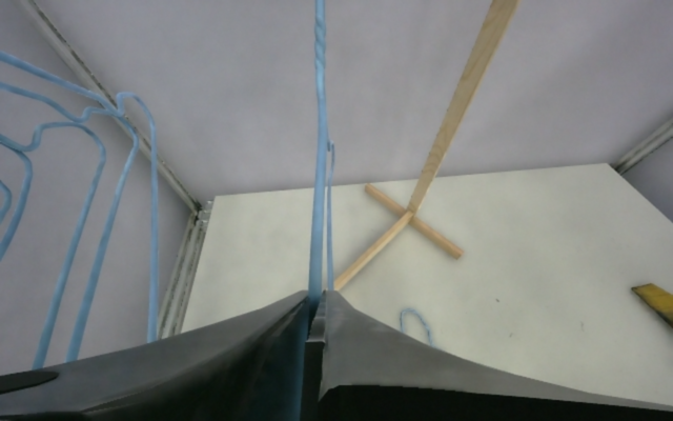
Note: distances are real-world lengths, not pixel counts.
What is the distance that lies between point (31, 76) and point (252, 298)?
17.39 inches

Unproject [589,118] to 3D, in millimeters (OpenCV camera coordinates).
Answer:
(589, -214, 555)

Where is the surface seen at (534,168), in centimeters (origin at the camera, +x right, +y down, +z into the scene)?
(56.9, -11.9, 68.4)

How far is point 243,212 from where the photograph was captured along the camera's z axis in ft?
1.96

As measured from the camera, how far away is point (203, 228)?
0.60 meters

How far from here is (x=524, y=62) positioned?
0.44 m

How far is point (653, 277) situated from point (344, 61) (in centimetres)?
75.4

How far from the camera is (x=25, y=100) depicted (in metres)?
0.29

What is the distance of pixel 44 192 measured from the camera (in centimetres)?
30.5

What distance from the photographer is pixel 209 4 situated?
33.0 cm

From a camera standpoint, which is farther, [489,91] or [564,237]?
[564,237]

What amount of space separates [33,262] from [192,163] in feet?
1.03

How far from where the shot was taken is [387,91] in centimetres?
45.4

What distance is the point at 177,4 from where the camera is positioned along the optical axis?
0.33m

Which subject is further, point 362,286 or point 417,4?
point 362,286

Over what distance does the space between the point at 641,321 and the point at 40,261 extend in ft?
3.14

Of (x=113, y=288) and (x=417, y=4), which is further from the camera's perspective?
(x=113, y=288)
